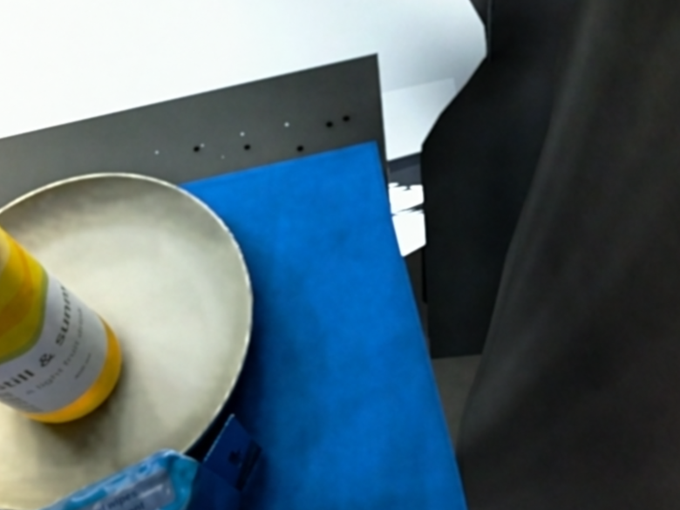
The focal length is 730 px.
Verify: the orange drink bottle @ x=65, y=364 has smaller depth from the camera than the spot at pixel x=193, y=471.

No.

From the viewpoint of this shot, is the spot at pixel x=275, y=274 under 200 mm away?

No.

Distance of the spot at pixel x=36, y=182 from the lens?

The depth of the spot at pixel x=36, y=182 is 483 mm.

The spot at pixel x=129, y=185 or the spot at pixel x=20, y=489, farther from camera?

Between the spot at pixel x=129, y=185 and the spot at pixel x=20, y=489, the more distant from the lens is the spot at pixel x=129, y=185.

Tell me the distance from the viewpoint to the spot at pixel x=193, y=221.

The picture puts the spot at pixel x=193, y=221 at a depth of 435 mm.

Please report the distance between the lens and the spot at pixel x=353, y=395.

The spot at pixel x=353, y=395 lies at roughly 385 mm from the camera.

